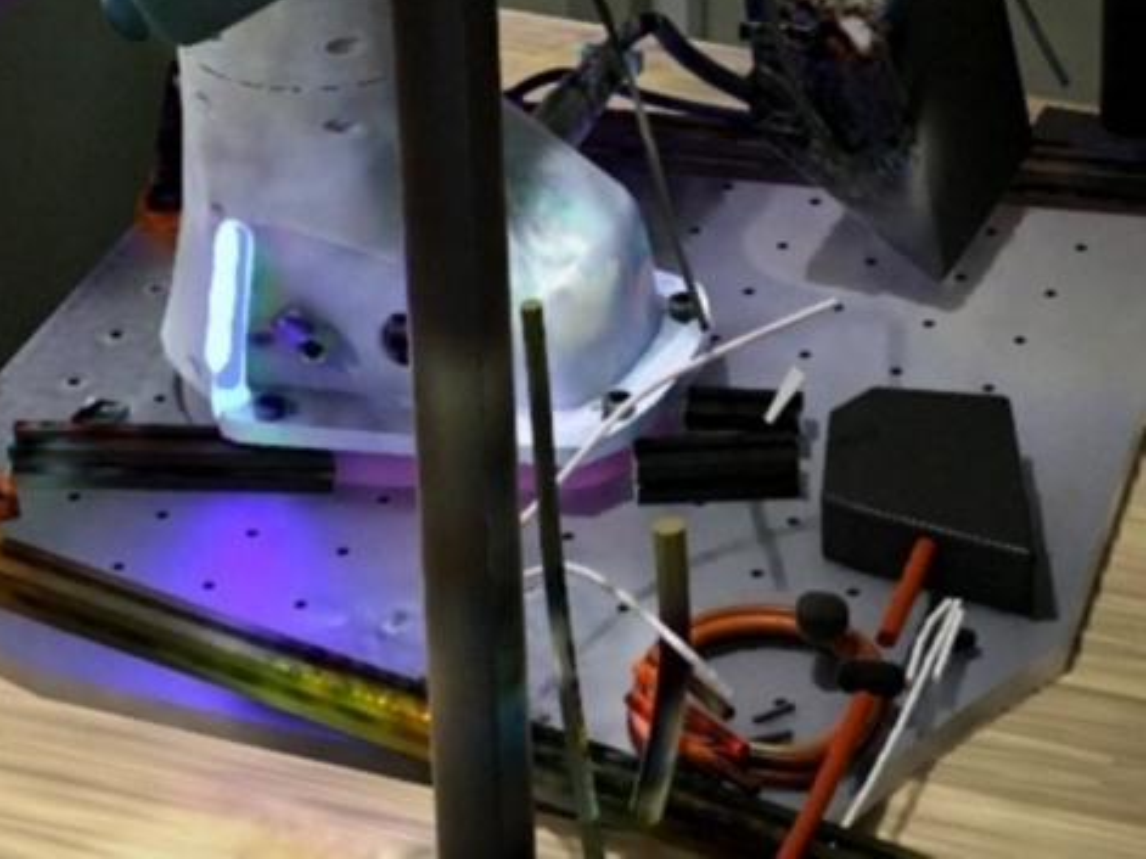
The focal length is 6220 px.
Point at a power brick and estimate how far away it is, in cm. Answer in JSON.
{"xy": [930, 451], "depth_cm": 242.8}
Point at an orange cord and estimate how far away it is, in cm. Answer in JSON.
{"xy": [777, 619], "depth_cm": 236.8}
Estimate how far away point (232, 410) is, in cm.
247.6
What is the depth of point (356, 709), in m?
2.337
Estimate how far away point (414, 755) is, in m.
2.321
